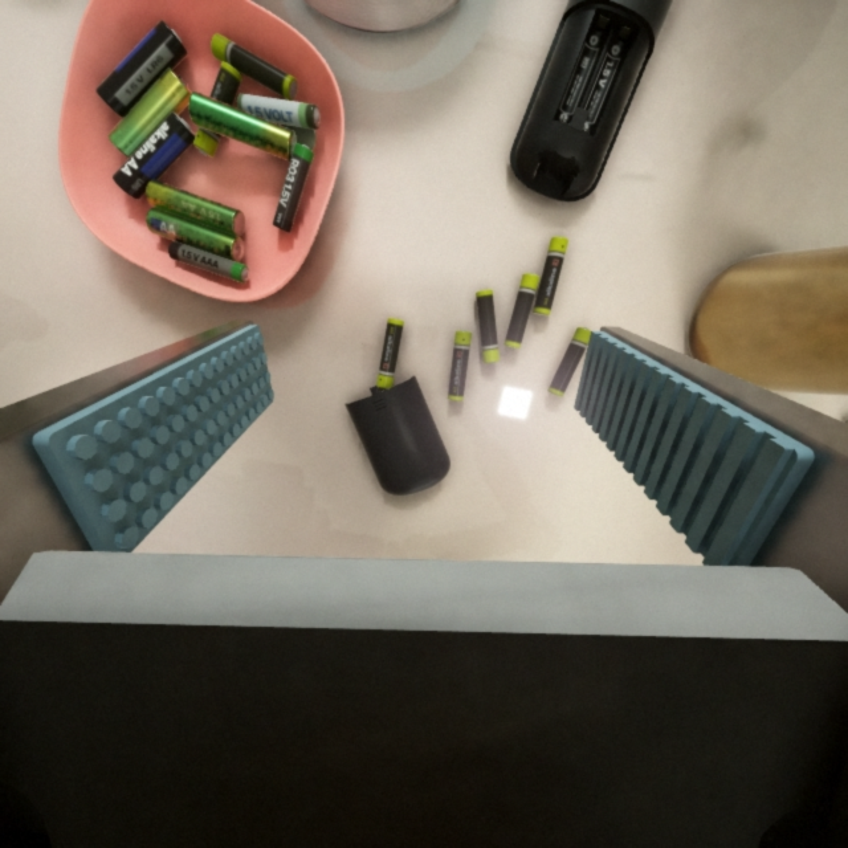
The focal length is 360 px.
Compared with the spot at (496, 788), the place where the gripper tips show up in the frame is higher.
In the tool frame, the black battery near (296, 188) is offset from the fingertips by 73 millimeters left, 55 millimeters up and 126 millimeters forward.
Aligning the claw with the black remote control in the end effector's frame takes 88 millimeters right and 97 millimeters up.
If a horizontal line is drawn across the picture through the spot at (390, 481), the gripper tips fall above it.
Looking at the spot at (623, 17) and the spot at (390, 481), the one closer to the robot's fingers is the spot at (390, 481).
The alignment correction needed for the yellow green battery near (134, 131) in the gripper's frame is 156 millimeters left and 80 millimeters up.
